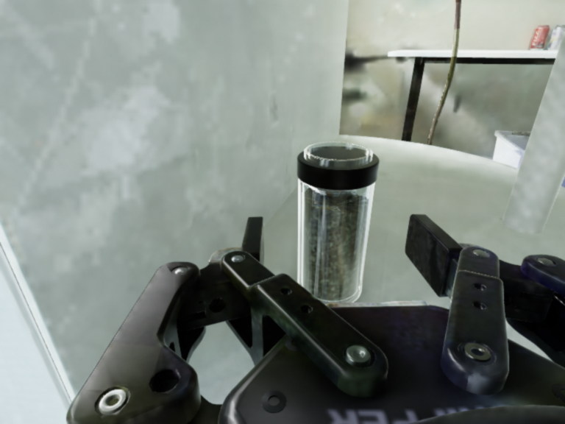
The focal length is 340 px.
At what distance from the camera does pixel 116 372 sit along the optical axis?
72 mm

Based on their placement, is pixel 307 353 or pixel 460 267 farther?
pixel 460 267

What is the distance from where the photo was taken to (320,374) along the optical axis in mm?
74

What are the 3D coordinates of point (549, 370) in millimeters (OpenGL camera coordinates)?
(60, -35, -75)

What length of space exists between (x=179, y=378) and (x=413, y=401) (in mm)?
48

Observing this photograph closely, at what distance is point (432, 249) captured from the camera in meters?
0.14

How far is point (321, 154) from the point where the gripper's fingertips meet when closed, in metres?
0.04

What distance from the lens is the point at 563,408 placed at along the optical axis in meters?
0.04

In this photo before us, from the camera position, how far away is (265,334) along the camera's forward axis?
0.321 feet

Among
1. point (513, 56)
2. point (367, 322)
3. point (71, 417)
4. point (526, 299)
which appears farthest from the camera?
point (513, 56)

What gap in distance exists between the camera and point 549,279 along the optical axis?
106 mm

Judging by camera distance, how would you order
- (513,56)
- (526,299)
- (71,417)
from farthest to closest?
1. (513,56)
2. (526,299)
3. (71,417)

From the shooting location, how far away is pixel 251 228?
0.479 ft

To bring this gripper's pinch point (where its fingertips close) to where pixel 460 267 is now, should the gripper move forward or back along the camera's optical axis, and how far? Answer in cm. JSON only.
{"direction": "back", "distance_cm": 6.1}

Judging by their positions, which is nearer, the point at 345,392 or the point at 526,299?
the point at 345,392

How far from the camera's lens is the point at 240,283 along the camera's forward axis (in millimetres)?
104

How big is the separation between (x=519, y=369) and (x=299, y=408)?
51mm

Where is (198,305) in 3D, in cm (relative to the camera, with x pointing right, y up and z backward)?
(-2.8, -3.1, -11.2)

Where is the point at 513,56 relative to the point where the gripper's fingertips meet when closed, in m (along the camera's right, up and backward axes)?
(0.905, 0.636, -1.185)

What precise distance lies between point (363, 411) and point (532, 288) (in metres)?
0.08

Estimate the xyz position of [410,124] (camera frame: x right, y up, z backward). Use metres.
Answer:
(0.744, 0.505, -1.948)

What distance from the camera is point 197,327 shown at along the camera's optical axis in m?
0.12

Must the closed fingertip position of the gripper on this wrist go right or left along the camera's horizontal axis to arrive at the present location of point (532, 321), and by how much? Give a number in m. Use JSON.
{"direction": "right", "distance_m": 0.061}

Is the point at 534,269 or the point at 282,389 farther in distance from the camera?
the point at 534,269

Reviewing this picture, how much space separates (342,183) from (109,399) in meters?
0.13

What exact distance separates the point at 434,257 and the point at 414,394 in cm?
7.9

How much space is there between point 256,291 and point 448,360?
4.9cm
